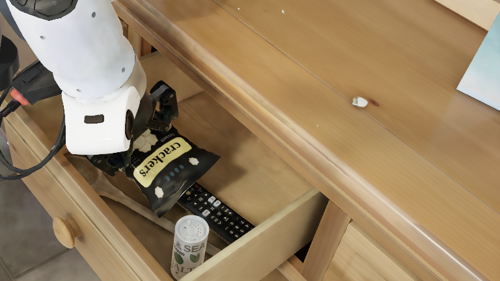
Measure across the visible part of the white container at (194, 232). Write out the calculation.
Real size ≈ 3.9 cm
Edge pixels: (173, 246), (205, 249)
Size in pixels = √((205 - 173)² + (249 - 246)²) = 32 px
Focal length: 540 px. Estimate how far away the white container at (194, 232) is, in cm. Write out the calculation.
Depth = focal length × real size / size in pixels = 540 × 3.9 / 32 = 65.8 cm
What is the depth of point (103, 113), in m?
0.567
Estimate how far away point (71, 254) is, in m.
1.395
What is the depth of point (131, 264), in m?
0.575
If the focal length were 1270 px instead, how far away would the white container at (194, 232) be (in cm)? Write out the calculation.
Depth = focal length × real size / size in pixels = 1270 × 3.9 / 32 = 154.8 cm
